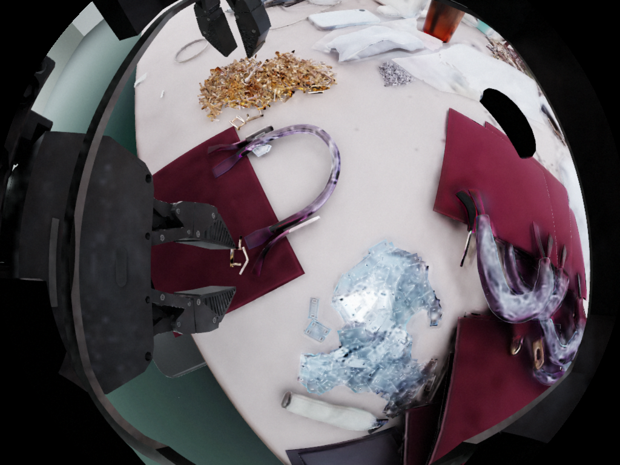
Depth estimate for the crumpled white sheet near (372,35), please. 0.269m
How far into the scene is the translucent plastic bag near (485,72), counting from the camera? 0.249m
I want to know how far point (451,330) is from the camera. 0.218m
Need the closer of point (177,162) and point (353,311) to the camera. point (353,311)
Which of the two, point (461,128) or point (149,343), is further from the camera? point (461,128)
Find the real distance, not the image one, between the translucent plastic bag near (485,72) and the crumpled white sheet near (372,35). 0.239m
